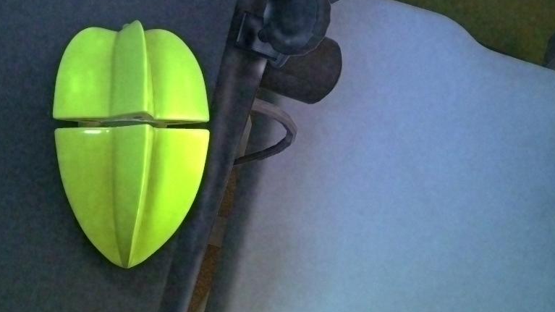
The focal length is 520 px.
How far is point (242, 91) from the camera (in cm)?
20.6
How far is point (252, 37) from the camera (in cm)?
20.5
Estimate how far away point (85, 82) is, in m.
0.159
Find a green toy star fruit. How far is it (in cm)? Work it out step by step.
Location: (105, 96)
Edge pixels: (57, 73), (202, 74)
Apparent size = sqrt((202 - 57)^2 + (74 - 73)^2) = 145 px
Physical size ≈ 4.6 cm
Distance from the camera = focal length * physical size / apparent size = 520 * 4.6 / 145 = 16.5 cm
